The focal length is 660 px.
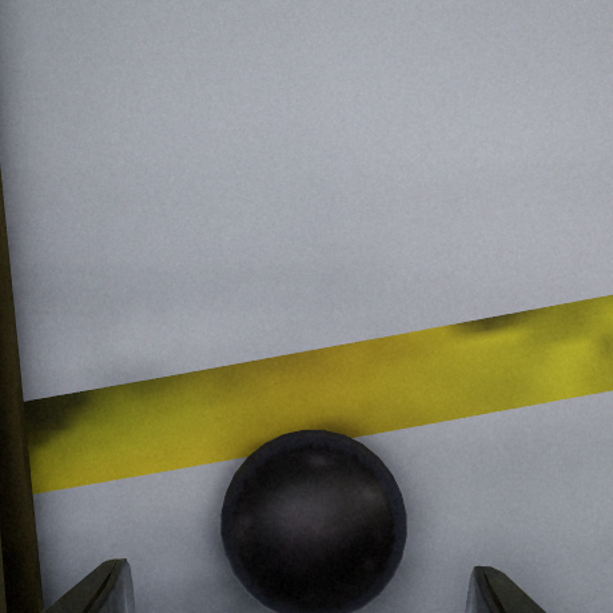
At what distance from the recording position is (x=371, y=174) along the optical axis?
12.4 cm

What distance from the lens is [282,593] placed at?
0.359 ft

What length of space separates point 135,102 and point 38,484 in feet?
0.242

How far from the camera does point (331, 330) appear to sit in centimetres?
12.1

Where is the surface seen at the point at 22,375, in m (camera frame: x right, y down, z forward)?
(-0.053, 0.013, 0.122)

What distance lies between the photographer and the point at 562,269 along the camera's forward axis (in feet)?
0.397

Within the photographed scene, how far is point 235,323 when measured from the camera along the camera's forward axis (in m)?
0.122

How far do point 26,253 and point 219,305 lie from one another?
0.038m

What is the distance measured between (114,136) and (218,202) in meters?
0.024

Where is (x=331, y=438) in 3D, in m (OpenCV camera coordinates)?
(0.004, 0.023, 0.114)

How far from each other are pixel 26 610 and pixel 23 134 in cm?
8.7

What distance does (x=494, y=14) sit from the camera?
127mm

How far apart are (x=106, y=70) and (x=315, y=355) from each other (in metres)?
0.069

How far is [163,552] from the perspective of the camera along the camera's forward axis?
0.385ft

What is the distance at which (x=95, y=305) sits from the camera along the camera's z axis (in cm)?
12.3

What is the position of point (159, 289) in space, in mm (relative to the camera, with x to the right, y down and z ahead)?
(-27, -3, 123)

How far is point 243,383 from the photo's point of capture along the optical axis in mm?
120
